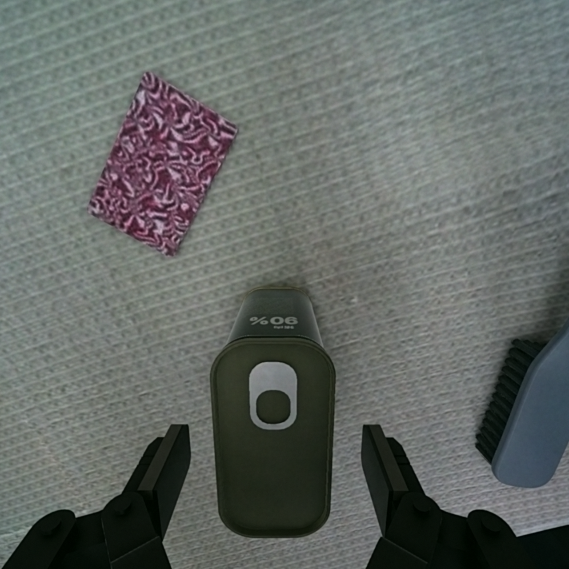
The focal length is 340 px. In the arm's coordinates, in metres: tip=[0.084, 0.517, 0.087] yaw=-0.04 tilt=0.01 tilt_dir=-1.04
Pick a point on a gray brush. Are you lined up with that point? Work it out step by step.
Gray brush: pixel (531, 403)
Spot straight below the gripper: (278, 358)
Gap right in the picture ≈ 0.157 m
Gap up in the picture ≈ -0.017 m
Picture right, in the arm's axes = (cos(yaw), sin(yaw)) = (cos(-0.04), sin(-0.04)) = (0.999, -0.040)
Picture up, in the arm's axes = (-sin(yaw), cos(yaw)) = (0.040, 0.999)
Move = gap right × picture right + gap up × picture up = 0.157 × (0.999, -0.040) + (-0.017) × (0.040, 0.999) = (0.156, -0.023) m
Target = tip + move = (0.084, 0.517) + (0.156, -0.023) = (0.240, 0.494) m
Length of the move = √(0.156² + (-0.023)²) = 0.158 m
Lined up (within 0.02 m)? 0.158 ≥ 0.02, so no
